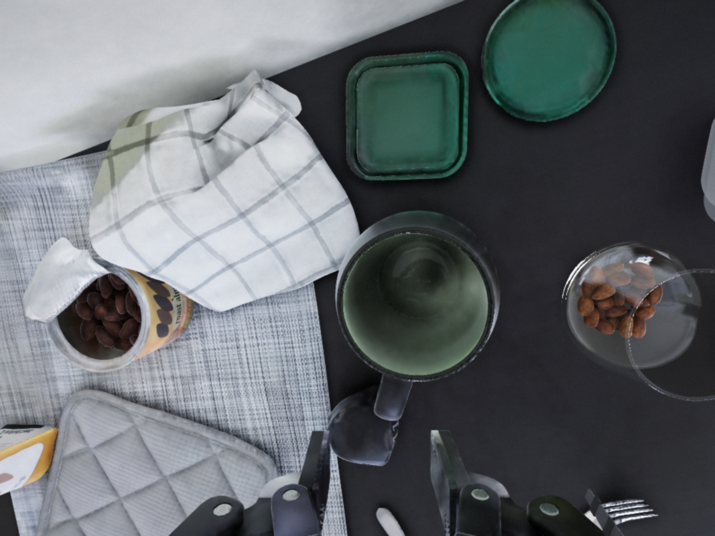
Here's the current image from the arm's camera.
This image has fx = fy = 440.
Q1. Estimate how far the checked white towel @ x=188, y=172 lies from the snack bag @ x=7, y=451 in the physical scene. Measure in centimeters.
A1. 28.1 centimeters

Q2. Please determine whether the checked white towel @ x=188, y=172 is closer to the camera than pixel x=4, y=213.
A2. yes

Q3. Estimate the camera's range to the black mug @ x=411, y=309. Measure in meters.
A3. 0.345 meters

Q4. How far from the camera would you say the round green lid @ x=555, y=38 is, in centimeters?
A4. 31.0 centimeters

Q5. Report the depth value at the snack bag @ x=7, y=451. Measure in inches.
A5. 14.4 inches

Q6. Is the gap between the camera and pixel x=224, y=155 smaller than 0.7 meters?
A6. yes

